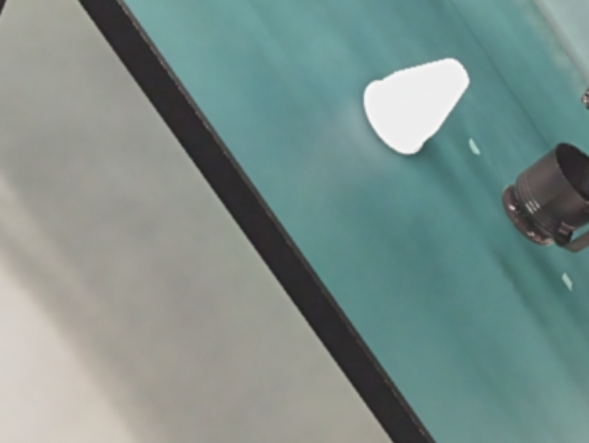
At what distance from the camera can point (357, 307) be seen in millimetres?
478

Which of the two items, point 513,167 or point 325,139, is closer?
point 325,139

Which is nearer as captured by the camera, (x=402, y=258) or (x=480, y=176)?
(x=402, y=258)

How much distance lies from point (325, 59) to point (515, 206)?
0.738 ft

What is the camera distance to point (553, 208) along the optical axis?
0.55 metres

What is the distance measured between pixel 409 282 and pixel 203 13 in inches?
11.04

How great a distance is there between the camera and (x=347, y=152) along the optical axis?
0.55 meters

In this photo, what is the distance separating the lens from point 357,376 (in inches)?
18.81

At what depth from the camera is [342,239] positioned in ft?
1.64

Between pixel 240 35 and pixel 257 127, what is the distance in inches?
3.46

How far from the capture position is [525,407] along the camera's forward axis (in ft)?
1.84

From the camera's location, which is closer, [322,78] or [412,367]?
[412,367]

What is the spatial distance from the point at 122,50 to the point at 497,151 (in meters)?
0.44

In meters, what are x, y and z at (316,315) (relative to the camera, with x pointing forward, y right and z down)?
(0.473, 0.017, 0.072)

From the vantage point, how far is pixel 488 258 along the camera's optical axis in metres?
0.62

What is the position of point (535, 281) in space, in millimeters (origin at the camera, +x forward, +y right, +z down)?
(657, 256, 64)

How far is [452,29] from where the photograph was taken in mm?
765
